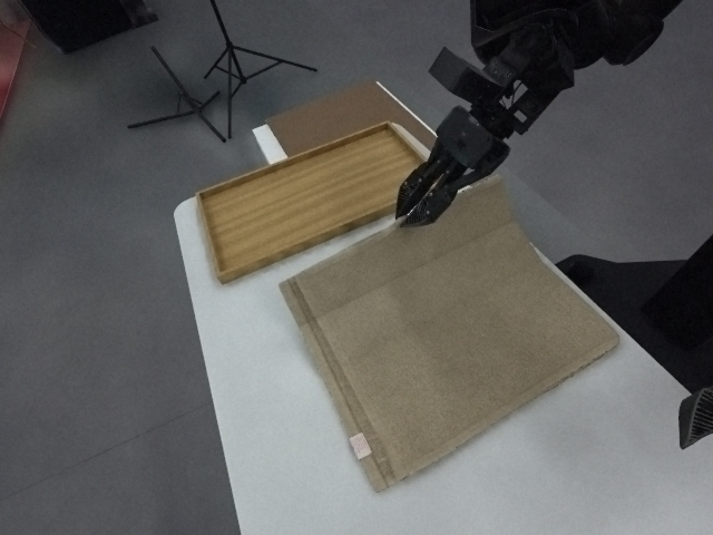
farther item, the white box at (270,149) vs the wooden tray wall at (218,188) = The white box
less depth (the brown towel at (426,378) vs the spot at pixel (285,215)) = The brown towel at (426,378)
farther target (the spot at pixel (593,477), the spot at pixel (109,302)) = The spot at pixel (109,302)
far object the spot at pixel (18,528) vs the spot at pixel (74,328) = The spot at pixel (74,328)
